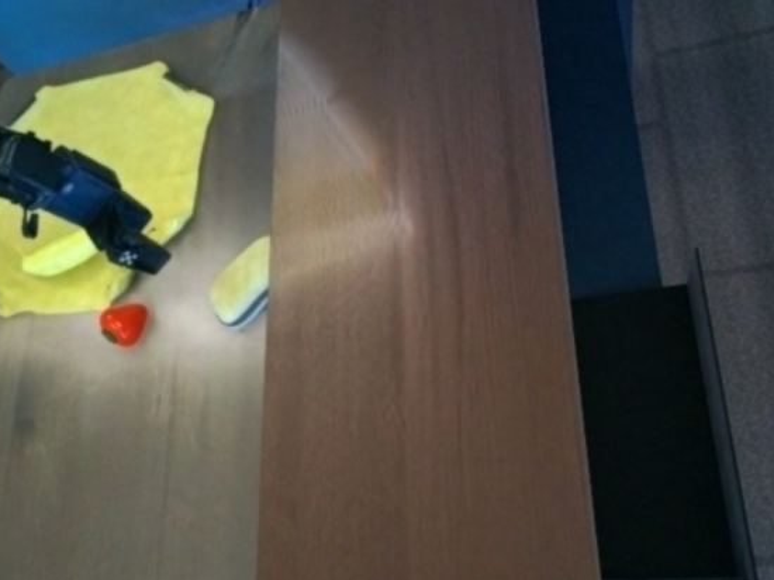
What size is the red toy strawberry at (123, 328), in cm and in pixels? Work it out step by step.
True size ≈ 4.0 cm
Endpoints: (123, 304), (123, 345)
Size in the image = 345 - 304 = 41 px
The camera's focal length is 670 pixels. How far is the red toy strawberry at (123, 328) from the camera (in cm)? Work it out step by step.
Distance = focal length * true size / size in the image = 670 * 4.0 / 41 = 65.4 cm
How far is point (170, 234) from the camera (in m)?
0.68
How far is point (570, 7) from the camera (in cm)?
66.3
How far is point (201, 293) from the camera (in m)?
0.66
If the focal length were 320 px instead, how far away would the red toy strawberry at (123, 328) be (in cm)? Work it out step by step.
Distance = focal length * true size / size in the image = 320 * 4.0 / 41 = 31.2 cm
